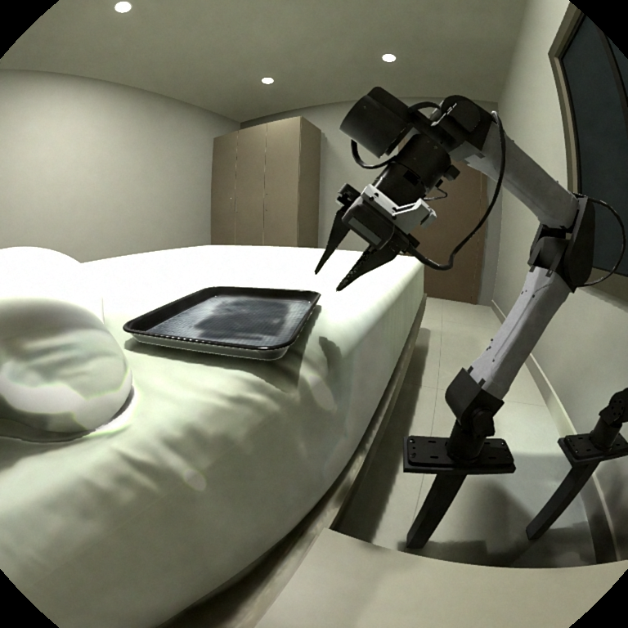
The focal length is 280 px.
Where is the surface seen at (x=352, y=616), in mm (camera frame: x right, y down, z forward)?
(35, 275, 144)

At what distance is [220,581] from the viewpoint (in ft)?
0.628

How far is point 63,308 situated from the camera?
0.173 metres

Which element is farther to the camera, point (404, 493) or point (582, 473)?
point (404, 493)

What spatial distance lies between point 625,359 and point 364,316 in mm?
899

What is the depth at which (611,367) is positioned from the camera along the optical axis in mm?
536

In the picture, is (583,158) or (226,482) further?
(583,158)

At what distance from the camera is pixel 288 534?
27.5 cm

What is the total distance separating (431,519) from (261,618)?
1.454 feet

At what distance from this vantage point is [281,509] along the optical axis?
0.259 m

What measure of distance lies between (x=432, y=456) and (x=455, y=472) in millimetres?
50

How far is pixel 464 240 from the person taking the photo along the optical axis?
0.943ft

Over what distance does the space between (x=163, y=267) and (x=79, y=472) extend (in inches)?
37.61

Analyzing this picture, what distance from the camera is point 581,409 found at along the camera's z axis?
66.8 cm

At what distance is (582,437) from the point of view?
350mm

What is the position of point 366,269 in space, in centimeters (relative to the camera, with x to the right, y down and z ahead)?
(5.7, -4.8, 29.5)

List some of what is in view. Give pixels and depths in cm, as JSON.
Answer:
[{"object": "tray", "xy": [281, 320], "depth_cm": 36.3}]
